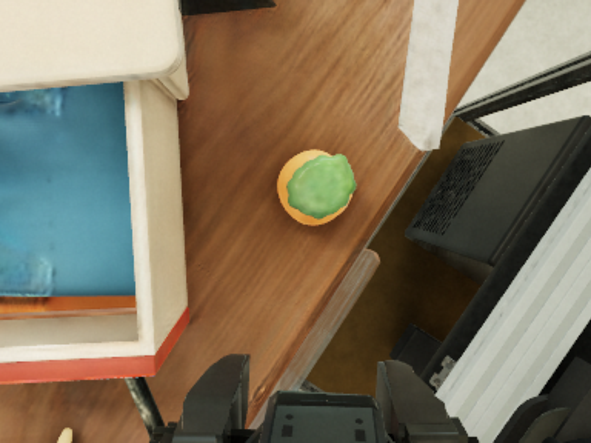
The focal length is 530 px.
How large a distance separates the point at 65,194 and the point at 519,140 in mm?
493

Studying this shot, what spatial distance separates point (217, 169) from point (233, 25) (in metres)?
0.075

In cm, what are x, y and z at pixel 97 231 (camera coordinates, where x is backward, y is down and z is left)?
(-23.8, 0.4, 8.8)

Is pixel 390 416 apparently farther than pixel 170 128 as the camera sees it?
No

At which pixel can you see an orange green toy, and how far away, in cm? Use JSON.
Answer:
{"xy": [305, 177], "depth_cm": 24.0}

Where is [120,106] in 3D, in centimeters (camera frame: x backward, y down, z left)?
(-22.7, -4.9, 7.4)

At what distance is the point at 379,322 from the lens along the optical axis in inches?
31.21

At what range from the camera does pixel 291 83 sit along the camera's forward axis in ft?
0.915

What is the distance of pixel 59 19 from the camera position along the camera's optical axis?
17.5cm

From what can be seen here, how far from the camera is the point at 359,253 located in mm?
290

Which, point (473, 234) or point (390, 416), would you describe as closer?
point (390, 416)

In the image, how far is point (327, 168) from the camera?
0.790ft

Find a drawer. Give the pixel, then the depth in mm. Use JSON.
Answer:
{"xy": [157, 286], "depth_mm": 209}

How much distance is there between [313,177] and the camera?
9.48 inches

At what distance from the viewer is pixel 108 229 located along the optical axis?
0.780ft

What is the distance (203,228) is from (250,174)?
0.037 meters

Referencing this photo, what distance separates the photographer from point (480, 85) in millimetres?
944

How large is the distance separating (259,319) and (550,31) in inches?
35.28

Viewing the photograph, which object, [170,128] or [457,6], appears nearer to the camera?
[170,128]
